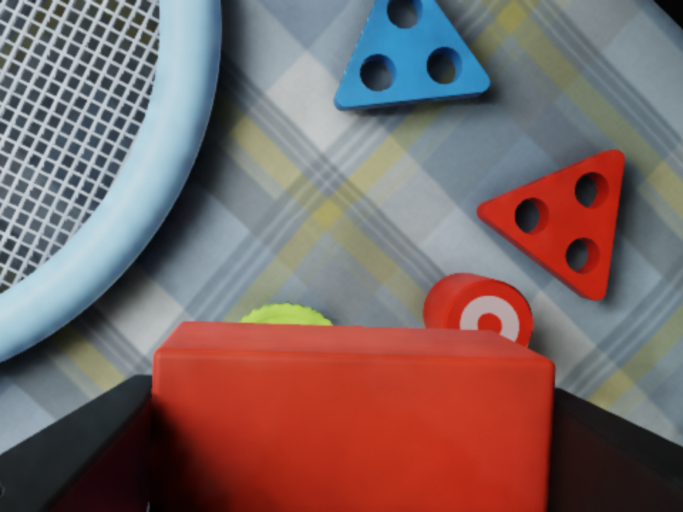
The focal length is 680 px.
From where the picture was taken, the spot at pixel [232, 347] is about 10 cm away.
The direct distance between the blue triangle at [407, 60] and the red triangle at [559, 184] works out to 6 cm.
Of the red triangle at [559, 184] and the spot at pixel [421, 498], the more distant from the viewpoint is the red triangle at [559, 184].
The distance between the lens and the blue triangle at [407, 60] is 22 cm.
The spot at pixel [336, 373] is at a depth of 10 cm.
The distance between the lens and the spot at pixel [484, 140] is 23 cm.
